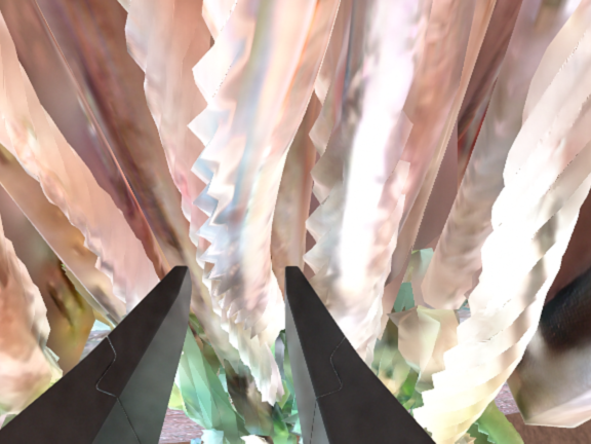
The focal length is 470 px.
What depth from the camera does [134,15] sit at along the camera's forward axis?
0.068m

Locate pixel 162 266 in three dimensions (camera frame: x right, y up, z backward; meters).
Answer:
(-0.050, -0.017, -0.172)

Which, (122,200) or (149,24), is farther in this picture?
(122,200)

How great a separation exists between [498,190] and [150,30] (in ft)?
0.299

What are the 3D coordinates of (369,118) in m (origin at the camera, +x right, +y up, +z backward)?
(0.013, 0.019, -0.084)

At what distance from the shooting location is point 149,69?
7.7 cm

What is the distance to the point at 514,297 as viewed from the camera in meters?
0.116

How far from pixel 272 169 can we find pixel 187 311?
0.223ft

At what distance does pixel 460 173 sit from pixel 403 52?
12.0 centimetres

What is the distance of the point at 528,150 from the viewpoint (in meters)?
0.096

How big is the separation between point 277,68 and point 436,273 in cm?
12.2

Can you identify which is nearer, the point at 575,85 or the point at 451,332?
the point at 575,85

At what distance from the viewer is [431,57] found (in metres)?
0.076

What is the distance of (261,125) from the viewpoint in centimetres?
7.3

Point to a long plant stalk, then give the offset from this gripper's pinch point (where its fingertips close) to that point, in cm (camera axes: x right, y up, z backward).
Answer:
(257, 40), offset (1.3, 3.9, 8.1)

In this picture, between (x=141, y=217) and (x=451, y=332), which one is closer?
(x=141, y=217)

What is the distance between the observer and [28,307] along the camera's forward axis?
13.9 cm

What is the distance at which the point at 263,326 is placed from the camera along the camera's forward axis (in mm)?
173
